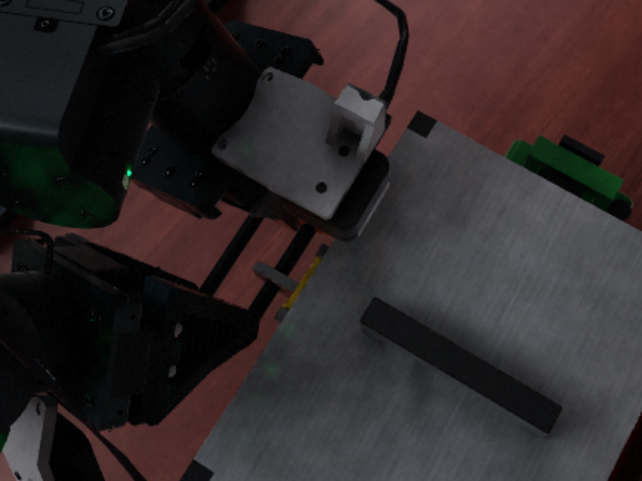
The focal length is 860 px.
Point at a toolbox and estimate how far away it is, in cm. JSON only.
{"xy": [512, 335], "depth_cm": 41.8}
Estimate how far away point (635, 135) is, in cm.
64.2
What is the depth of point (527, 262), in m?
0.430
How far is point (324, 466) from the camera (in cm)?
40.0
